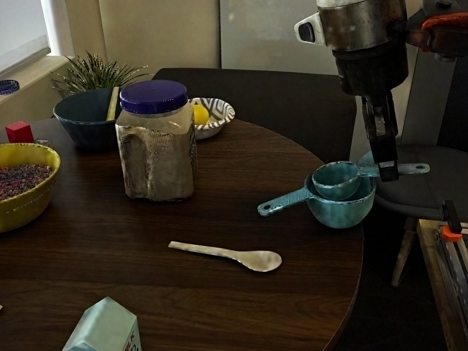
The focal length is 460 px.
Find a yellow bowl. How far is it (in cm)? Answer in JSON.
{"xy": [19, 215], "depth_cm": 61.0}
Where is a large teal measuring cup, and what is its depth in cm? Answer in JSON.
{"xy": [341, 219], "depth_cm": 58.5}
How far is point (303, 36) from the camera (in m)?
0.544
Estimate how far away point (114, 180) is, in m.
0.739
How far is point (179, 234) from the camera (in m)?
0.615
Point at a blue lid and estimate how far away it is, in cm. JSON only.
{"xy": [134, 98], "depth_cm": 61.8}
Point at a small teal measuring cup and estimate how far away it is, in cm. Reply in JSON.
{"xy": [345, 184], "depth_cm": 58.0}
